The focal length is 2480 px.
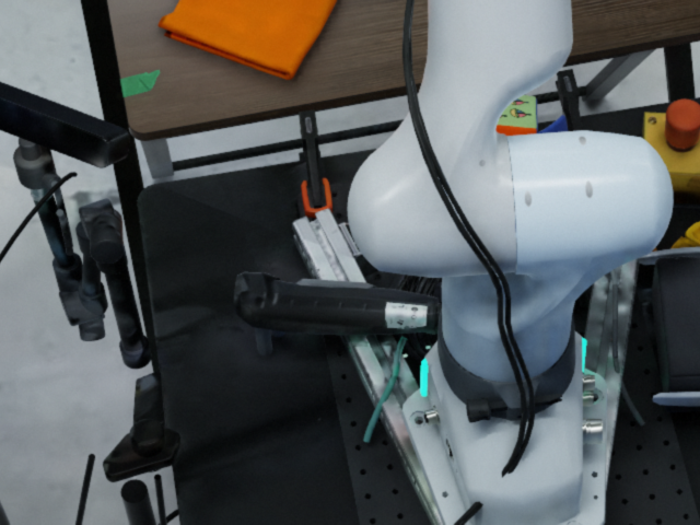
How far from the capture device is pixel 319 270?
2.34 m

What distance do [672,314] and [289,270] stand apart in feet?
1.25

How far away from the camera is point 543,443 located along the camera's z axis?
2.13m

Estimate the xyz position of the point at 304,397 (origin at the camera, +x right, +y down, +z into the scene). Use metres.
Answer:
(-0.043, 0.127, 2.331)

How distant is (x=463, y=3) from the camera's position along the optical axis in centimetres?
187.6

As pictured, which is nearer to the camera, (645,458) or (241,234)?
(645,458)

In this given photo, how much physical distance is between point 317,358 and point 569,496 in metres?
0.32

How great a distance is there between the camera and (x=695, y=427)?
2298 millimetres

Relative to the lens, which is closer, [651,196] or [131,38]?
[651,196]

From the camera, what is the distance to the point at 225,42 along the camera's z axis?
2.53 m

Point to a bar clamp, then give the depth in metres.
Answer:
(316,195), 2.412 metres

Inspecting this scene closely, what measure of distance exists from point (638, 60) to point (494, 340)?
1045mm

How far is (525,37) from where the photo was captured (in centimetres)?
187.6

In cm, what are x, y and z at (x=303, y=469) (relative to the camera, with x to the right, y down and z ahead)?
(-4.3, 19.2, 229.2)

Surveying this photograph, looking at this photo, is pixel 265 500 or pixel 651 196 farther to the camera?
pixel 265 500

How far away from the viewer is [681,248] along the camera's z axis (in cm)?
232.8

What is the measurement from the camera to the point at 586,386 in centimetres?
217.8

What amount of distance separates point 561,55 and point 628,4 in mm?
678

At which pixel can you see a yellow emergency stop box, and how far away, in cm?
[695, 174], 237.7 cm
